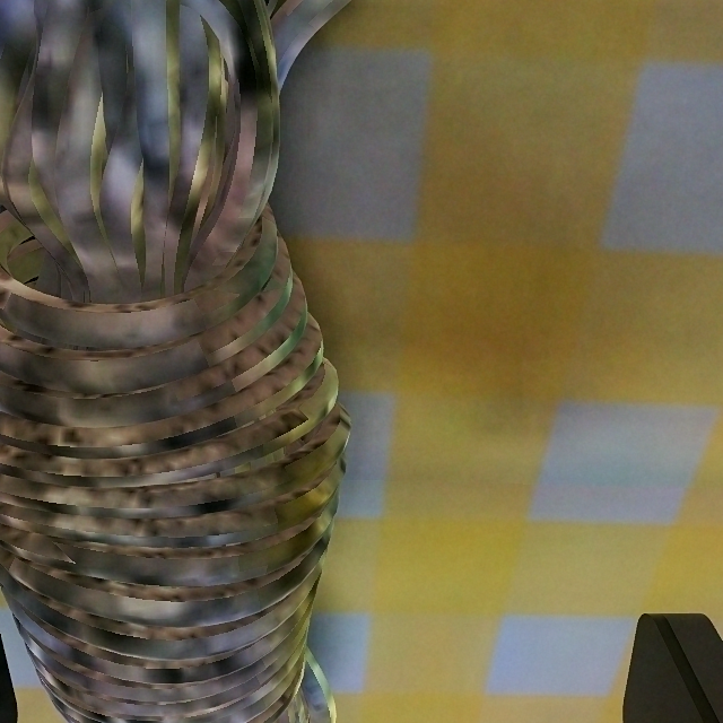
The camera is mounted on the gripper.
Q: The surface at (141, 418) is how far from the surface at (292, 356), in cm? Round it.
A: Roughly 2cm in a straight line.
Q: Which one is more distant from the lens: the surface at (689, 223) or the surface at (127, 155)?
A: My answer is the surface at (689, 223).
Q: distance the surface at (79, 72) and the surface at (681, 189)
[cm] Round it.
A: Estimated: 8cm.
